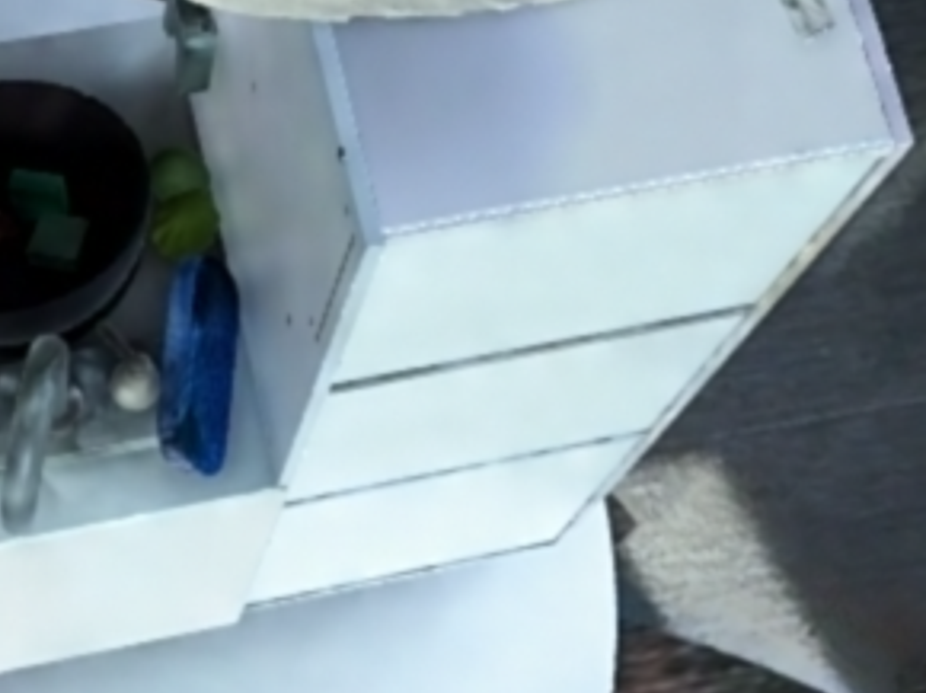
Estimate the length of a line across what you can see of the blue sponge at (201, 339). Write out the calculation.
Actual span ≈ 12.3 cm
Endpoints: (186, 475), (211, 256)
Span in the image = sqrt((211 - 186)^2 + (475 - 256)^2) = 220 px
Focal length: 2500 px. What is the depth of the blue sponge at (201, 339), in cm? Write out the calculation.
Depth = focal length * actual span / span in the image = 2500 * 12.3 / 220 = 139.8 cm
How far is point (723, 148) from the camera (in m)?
1.11
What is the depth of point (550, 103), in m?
1.10
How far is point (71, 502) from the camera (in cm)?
140.7
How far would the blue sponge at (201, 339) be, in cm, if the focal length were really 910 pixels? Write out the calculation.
Depth = focal length * actual span / span in the image = 910 * 12.3 / 220 = 50.9 cm
